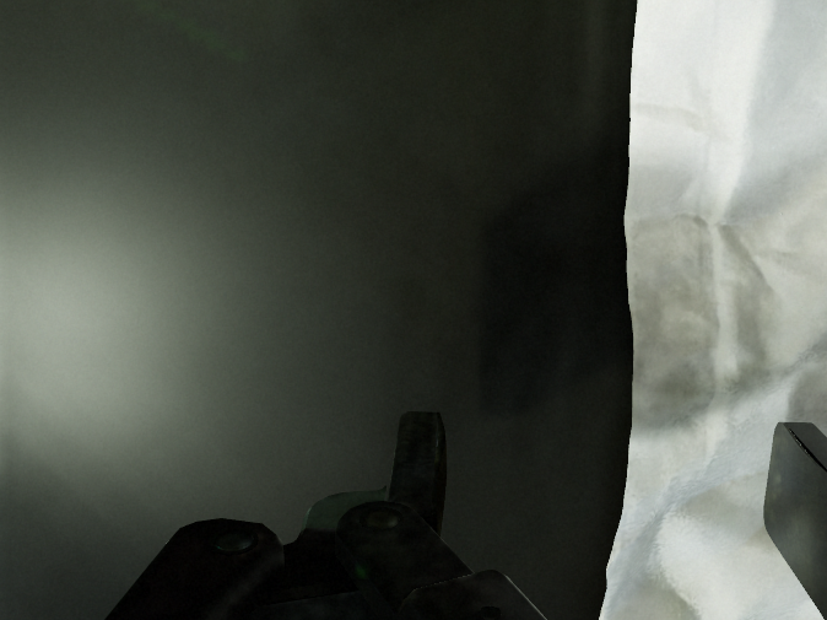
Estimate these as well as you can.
pixel (x=214, y=103) distance along gripper axis - 0.022 meters
pixel (x=34, y=349) left-right relation to gripper - left
Image-frame vertical shift to point the jaws at pixel (x=34, y=349) - up
distance from fingertips to pixel (x=165, y=440) - 0.091 meters
